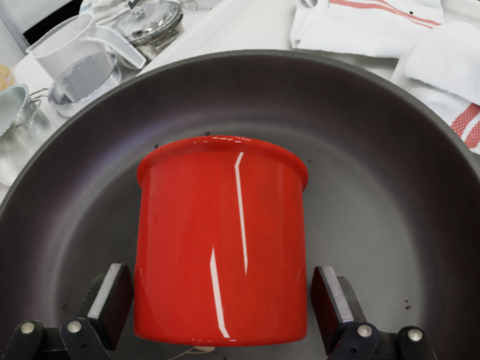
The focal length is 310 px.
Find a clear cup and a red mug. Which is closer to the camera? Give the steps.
Clear cup: at (69, 52), depth: about 26.9 cm
Red mug: at (226, 227), depth: about 11.0 cm
Depths: 11.0 < 26.9
Closer to the camera: red mug
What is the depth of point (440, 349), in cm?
11.0
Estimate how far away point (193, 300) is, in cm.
9.7
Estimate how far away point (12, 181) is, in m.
0.267
